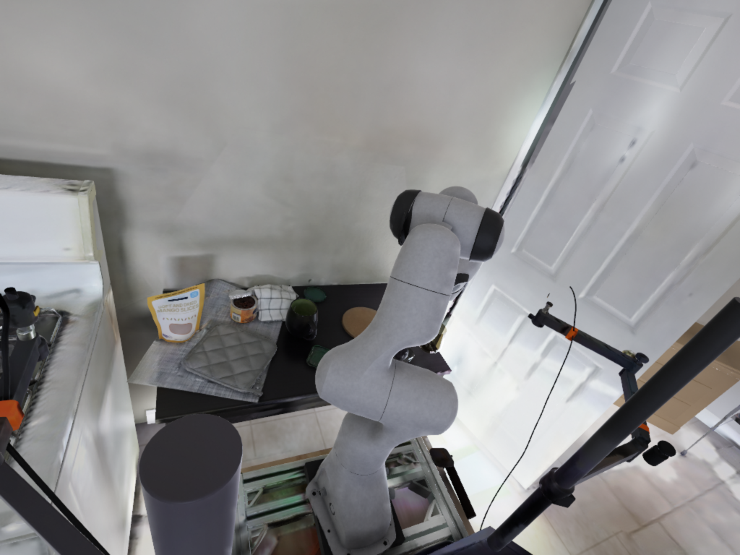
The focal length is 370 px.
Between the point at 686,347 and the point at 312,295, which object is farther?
the point at 312,295

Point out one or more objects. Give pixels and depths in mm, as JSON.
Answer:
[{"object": "grey quilted pot holder", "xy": [223, 347], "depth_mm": 1101}, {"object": "grey woven placemat", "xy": [166, 370], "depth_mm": 1002}, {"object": "dark green mug", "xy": [307, 321], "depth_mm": 1169}, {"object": "can", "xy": [247, 316], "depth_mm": 1199}]

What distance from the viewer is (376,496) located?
0.734 metres

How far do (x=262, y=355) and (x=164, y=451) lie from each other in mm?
1052

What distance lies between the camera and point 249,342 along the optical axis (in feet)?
3.735

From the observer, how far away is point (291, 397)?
1.034 meters

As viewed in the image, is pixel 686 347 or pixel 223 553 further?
pixel 686 347

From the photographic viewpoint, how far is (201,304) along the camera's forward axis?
3.515 ft

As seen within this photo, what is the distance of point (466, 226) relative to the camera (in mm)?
649

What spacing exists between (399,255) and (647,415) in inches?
15.84

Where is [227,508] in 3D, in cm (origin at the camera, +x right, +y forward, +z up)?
(-4.7, 12.1, -7.6)

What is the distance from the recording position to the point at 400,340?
592mm

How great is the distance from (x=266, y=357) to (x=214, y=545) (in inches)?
40.49

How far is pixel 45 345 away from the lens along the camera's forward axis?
50.0 centimetres

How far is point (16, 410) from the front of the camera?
0.409 m

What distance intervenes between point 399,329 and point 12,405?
48.3 cm

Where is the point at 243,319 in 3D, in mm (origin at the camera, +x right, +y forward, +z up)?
(-412, 1200, -138)

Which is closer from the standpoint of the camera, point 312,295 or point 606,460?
point 606,460
